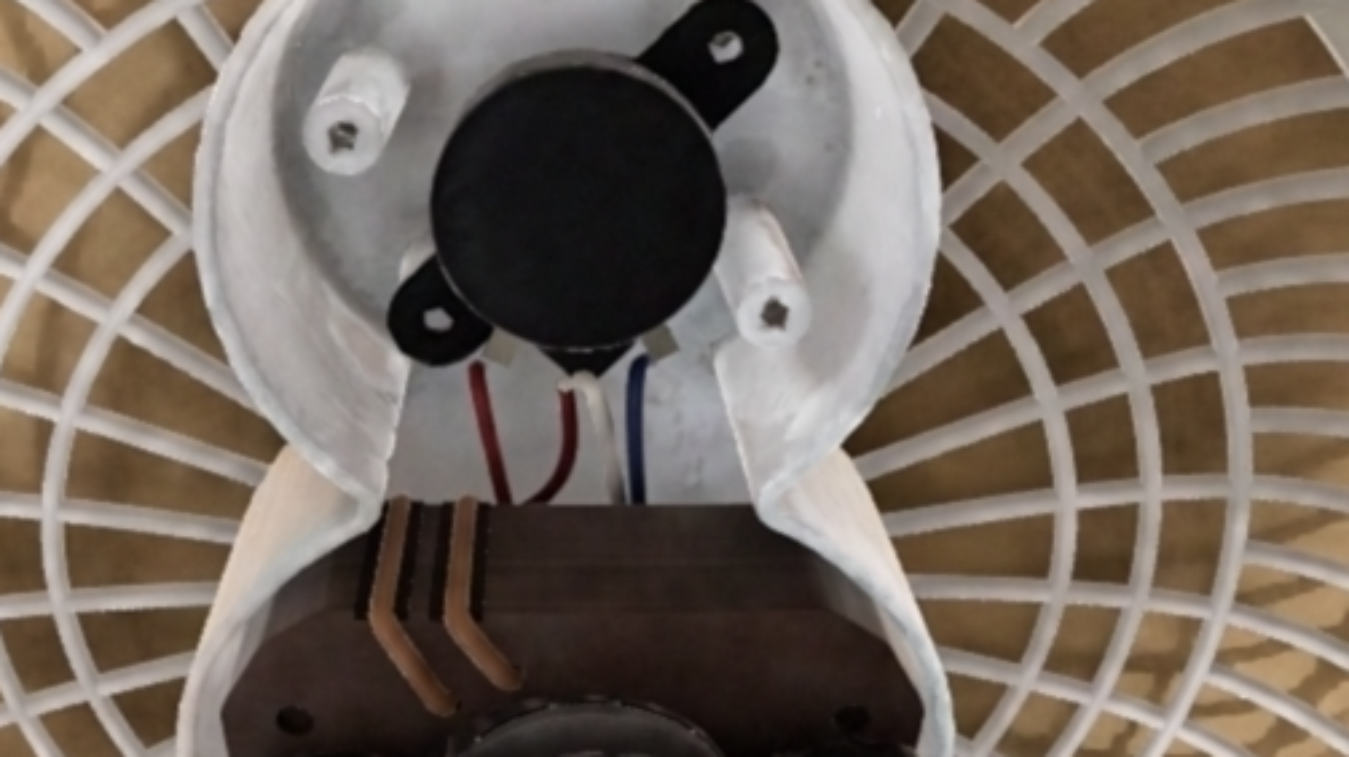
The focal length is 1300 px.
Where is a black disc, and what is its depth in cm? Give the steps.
Position in the image: (596, 224)
Endpoints: (445, 135), (726, 227)
Apparent size = √((726 − 445)² + (227 − 135)²) = 296 px
Actual size ≈ 2.3 cm
Distance from the camera = focal length × actual size / apparent size = 1300 × 2.3 / 296 = 10.1 cm
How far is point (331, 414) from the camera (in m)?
0.102
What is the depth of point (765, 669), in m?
0.098
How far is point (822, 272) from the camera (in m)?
0.113
